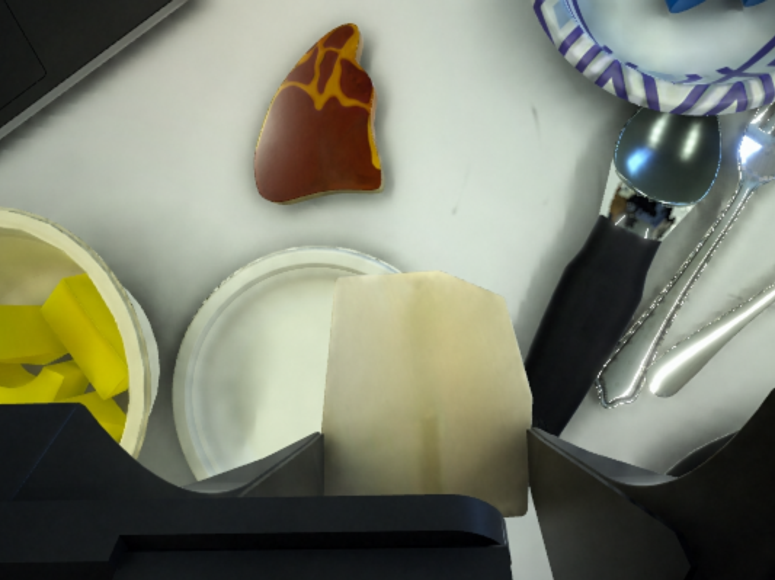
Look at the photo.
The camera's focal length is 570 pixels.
To bring the tool in line with the brown toy steak, nudge it left.
In this image, the depth of the ice cream scoop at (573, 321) is roughly 9.8 in.
Relative to my fingers, the yellow wedge block at (10, 342) is on my left.
Ignoring sideways offset, the yellow wedge block at (10, 342) is ahead of the fingertips along the approach axis by 3.6 in.
Measured from the fingertips, the silver fork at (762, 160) is 8.2 in away.
